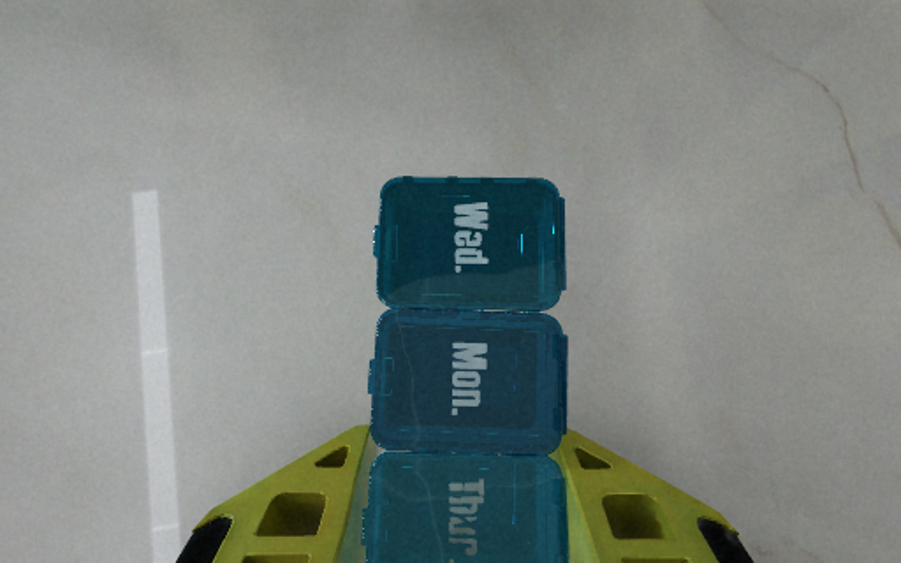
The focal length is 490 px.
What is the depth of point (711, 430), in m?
0.16
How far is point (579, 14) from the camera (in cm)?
17.7
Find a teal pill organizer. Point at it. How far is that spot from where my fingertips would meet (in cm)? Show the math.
Where the fingertips would meet: pixel (460, 427), depth ≈ 12.0 cm
Teal pill organizer: pixel (472, 477), depth ≈ 9.8 cm
Forward = object depth - fingertip depth = 9.8 - 12.0 = -2.2 cm
Right of the fingertips ≈ 0.2 cm
Down from the fingertips ≈ 0.3 cm
Total distance = √(forward² + right² + down²) = √((-2.2)² + 0.2² + 0.3²) = 2.2 cm
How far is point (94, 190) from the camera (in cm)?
16.0
